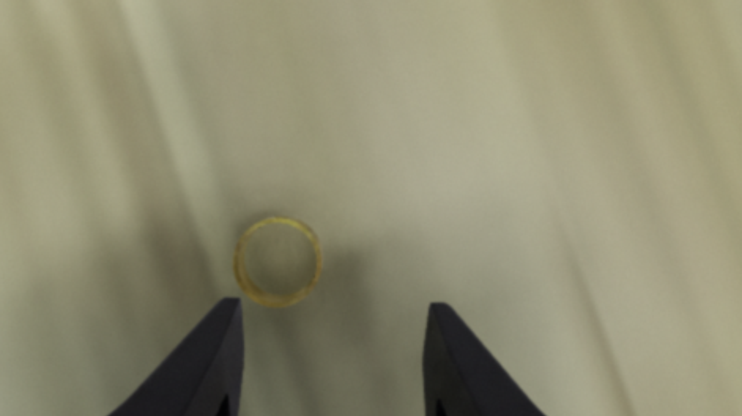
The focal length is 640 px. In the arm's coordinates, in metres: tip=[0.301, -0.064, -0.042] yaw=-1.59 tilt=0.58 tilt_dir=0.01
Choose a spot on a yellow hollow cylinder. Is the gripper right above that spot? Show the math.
Yellow hollow cylinder: pixel (238, 268)
Where the gripper would land: (338, 289)
Offset right in the image ≈ -0.022 m
Offset up in the image ≈ 0.005 m
Image right, in the arm's axes = (cos(yaw), sin(yaw)) = (cos(-1.59), sin(-1.59)) = (-0.019, -1.000)
Image up, in the arm's axes = (-sin(yaw), cos(yaw)) = (1.000, -0.019)
Move = offset right × image right + offset up × image up = -0.022 × (-0.019, -1.000) + 0.005 × (1.000, -0.019) = (0.005, 0.022) m
Target = tip + move = (0.301, -0.064) + (0.005, 0.022) = (0.306, -0.042) m
Length of the move = √(0.005² + 0.022²) = 0.023 m
Lined up (within 0.02 m)? 0.023 ≥ 0.02, so no
